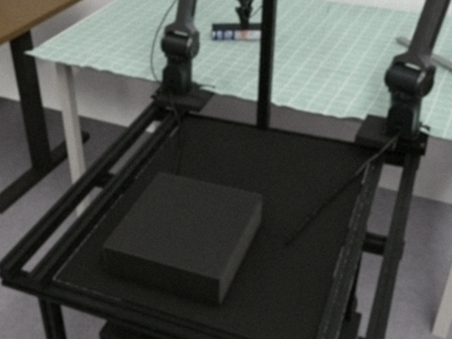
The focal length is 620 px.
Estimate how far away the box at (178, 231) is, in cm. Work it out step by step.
Real size ≈ 24.3 cm
Endpoints: (125, 216), (245, 252)
Size in pixels = √((245 − 125)² + (252 − 216)²) = 125 px
Depth = focal length × real size ÷ size in pixels = 620 × 24.3 ÷ 125 = 120.5 cm
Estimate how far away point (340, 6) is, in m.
2.241
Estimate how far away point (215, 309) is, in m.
1.103
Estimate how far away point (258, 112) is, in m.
1.599
